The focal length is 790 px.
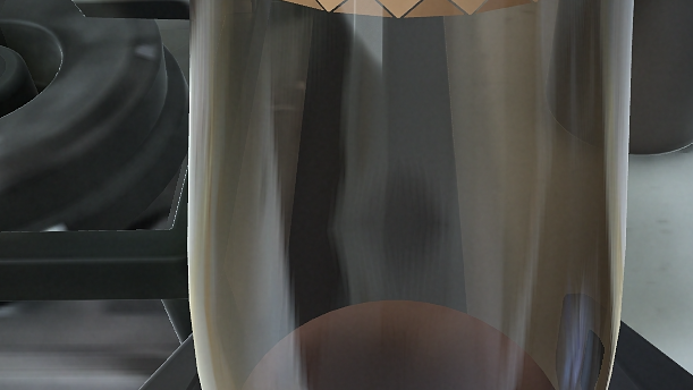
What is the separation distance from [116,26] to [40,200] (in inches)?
2.91

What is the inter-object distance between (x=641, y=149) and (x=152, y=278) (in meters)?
0.186

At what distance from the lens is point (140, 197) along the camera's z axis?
258 millimetres

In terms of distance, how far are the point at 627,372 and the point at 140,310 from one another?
175 mm

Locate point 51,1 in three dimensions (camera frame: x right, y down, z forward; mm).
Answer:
(-110, -72, 294)

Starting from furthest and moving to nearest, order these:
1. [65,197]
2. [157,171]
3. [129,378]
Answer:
[157,171] > [65,197] > [129,378]

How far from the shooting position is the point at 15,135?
0.784 feet

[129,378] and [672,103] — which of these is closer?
[129,378]

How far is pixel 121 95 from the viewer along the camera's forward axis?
25.1 centimetres

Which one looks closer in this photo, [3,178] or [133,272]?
[133,272]

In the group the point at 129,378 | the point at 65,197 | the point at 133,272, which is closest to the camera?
the point at 133,272

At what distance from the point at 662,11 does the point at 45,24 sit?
0.211 m

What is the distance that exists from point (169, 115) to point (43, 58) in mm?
61

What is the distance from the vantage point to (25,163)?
23.0cm

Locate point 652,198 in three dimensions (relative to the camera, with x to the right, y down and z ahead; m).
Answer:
(0.106, 0.001, 0.273)

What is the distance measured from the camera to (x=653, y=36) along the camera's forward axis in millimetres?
251

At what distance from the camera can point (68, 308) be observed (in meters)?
0.235

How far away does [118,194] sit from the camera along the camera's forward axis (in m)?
0.251

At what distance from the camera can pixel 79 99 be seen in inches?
9.81

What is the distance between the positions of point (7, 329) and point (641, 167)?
21.8 centimetres

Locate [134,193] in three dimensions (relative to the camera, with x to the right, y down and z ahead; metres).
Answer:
(-0.069, -0.001, 0.256)

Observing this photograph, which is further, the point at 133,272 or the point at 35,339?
the point at 35,339

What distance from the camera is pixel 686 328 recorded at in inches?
9.27
